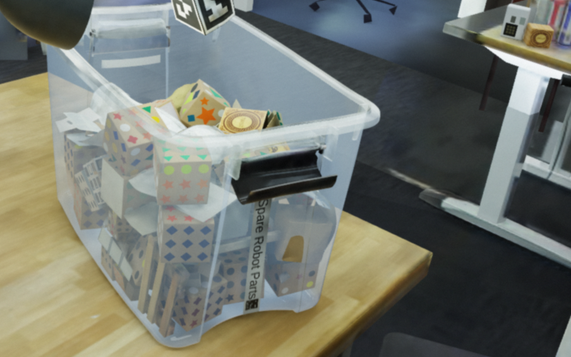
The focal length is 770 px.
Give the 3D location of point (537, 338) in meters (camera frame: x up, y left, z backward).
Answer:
(-0.467, -0.738, -2.242)

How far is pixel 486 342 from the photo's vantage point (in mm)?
2195

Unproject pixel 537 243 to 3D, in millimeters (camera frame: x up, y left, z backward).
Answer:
(-222, -860, -2622)

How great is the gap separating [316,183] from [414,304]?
1.54m

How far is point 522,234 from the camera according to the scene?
266.7cm

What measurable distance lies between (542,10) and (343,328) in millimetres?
1814

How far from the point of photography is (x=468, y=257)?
258.5cm

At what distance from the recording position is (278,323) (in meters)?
0.99

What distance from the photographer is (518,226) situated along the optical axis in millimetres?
2711

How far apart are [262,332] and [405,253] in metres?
0.31

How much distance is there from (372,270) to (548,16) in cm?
166.6

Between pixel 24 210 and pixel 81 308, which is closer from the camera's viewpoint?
pixel 81 308

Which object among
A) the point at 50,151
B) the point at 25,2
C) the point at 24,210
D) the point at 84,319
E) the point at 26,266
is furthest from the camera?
the point at 50,151

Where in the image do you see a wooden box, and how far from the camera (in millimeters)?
(539, 36), 2369 millimeters

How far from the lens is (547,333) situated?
2270 millimetres

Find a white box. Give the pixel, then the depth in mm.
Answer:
(521, 13), 2391 mm

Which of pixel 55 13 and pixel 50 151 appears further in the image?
pixel 50 151

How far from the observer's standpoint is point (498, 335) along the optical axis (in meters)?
2.23

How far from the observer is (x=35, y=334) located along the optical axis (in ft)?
3.00
